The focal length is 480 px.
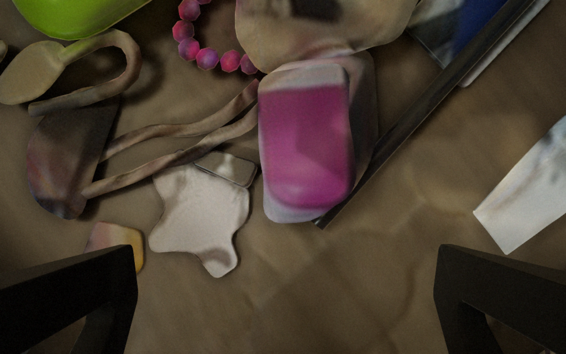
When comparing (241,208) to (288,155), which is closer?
(288,155)

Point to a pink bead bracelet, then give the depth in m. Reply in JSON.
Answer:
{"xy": [211, 58], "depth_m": 0.188}

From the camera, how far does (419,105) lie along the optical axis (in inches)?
7.50

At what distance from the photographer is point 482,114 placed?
202 millimetres

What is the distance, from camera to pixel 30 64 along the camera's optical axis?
0.613ft

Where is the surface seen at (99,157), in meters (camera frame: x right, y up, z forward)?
(-0.075, 0.008, 0.197)

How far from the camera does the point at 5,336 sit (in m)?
0.06

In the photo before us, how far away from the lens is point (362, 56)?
0.623ft

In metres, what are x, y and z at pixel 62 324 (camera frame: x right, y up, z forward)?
(-0.035, -0.023, 0.076)

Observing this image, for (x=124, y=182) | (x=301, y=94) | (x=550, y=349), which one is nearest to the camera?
(x=550, y=349)

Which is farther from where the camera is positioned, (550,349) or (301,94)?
(301,94)

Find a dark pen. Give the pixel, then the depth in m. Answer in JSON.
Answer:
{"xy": [398, 133], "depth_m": 0.190}

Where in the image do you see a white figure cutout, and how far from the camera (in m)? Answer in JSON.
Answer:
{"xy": [187, 218], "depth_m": 0.197}

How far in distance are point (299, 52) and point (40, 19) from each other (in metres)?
0.10

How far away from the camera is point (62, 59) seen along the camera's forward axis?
0.18 m

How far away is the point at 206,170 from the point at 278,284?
0.06 meters

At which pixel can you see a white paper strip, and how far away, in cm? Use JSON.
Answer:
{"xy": [507, 207], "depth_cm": 19.8}

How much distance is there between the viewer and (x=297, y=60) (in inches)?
6.93

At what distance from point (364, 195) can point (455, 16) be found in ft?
0.28

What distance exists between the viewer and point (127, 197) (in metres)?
0.20

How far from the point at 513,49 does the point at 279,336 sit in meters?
0.15
